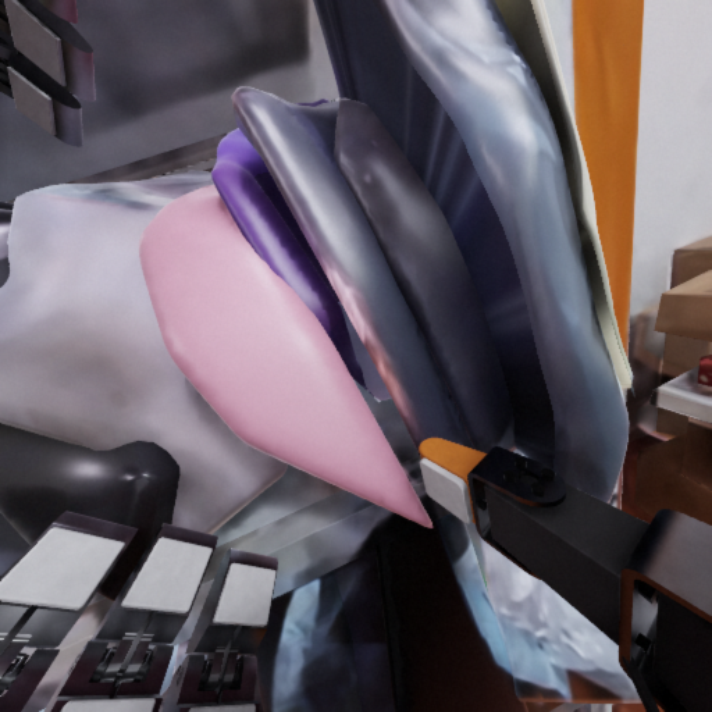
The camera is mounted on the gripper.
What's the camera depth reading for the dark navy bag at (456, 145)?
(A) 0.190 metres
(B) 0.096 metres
B

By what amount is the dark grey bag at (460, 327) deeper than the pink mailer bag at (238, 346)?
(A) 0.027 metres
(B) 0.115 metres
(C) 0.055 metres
A

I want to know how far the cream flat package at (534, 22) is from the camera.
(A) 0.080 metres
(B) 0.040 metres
A

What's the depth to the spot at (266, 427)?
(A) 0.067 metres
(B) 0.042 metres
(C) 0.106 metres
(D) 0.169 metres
C

